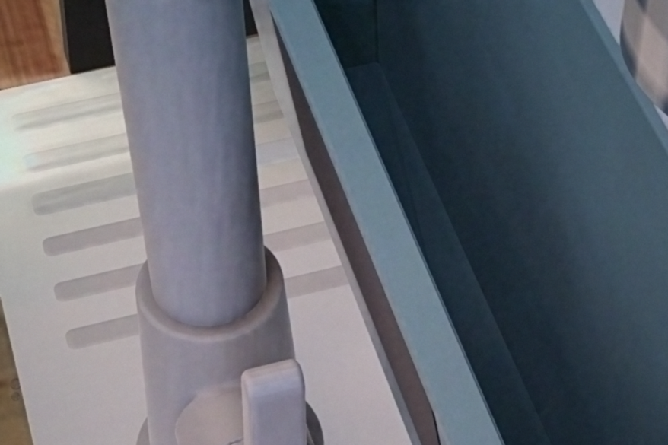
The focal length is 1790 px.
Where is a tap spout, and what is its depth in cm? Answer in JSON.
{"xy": [193, 198], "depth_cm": 37.8}
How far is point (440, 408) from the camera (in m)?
0.267
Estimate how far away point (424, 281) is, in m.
0.283
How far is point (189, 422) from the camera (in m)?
0.421
